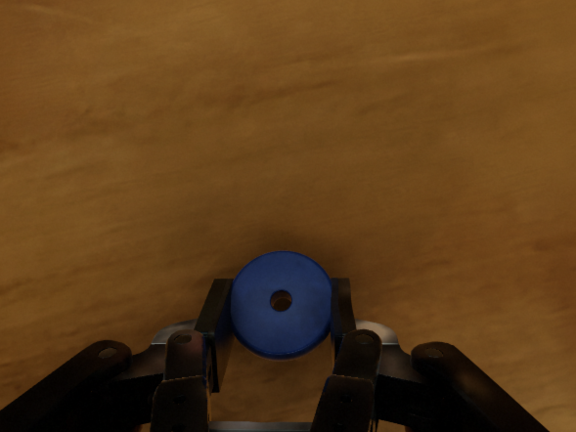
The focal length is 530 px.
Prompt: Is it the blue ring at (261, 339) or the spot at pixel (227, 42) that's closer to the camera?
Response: The blue ring at (261, 339)

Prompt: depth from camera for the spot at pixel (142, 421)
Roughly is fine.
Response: About 15 cm

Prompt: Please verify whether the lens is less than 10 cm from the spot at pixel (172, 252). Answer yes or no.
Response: No

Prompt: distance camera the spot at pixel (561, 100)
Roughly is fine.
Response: About 20 cm

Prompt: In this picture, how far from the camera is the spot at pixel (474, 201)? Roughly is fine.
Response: About 21 cm

